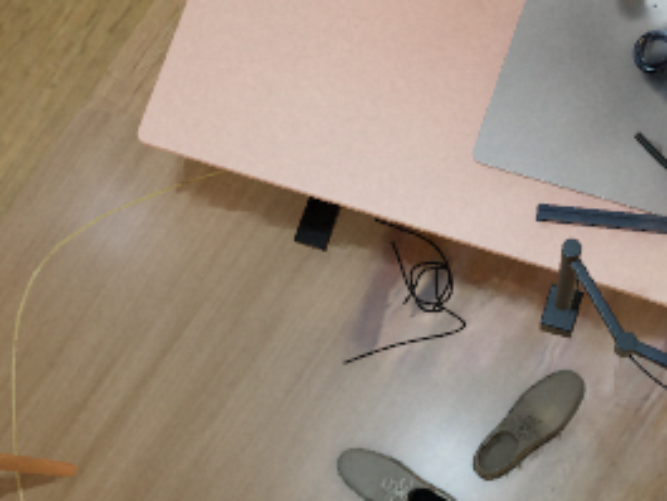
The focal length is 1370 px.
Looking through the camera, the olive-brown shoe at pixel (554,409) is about 2.94 meters away.
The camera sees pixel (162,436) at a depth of 3.11 meters.
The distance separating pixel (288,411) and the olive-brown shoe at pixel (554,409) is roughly 0.59 meters.
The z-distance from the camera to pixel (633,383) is 2.99 meters.
